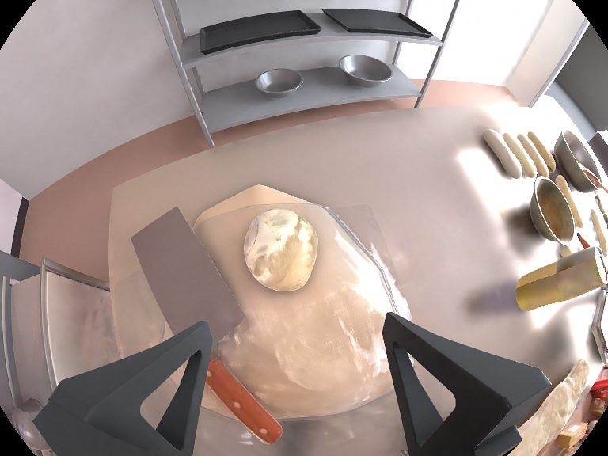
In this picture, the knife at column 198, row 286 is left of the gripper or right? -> Left
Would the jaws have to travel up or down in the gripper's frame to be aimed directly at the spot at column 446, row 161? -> Up
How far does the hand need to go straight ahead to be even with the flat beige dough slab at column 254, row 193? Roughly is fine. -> About 24 centimeters
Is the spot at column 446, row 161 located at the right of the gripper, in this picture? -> Yes
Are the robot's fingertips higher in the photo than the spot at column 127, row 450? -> Yes
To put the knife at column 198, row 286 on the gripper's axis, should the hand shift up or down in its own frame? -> Down
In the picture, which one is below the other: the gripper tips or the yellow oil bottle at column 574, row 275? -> The gripper tips
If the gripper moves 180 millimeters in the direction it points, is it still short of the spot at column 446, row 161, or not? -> Yes
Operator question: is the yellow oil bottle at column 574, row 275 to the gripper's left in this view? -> No
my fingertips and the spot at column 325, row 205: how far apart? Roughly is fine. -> About 27 centimeters
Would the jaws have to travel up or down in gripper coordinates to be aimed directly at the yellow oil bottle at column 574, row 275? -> Down
